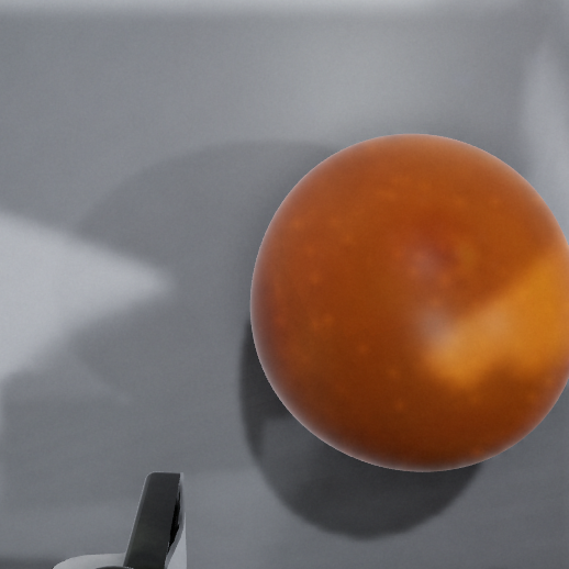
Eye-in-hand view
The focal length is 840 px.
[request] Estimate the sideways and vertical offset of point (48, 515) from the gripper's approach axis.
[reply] left by 8 centimeters / down by 4 centimeters
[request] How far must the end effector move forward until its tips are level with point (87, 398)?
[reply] 6 centimeters
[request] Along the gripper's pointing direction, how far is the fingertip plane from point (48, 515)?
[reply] 6 centimeters
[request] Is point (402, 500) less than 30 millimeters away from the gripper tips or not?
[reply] no
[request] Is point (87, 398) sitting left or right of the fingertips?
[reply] left
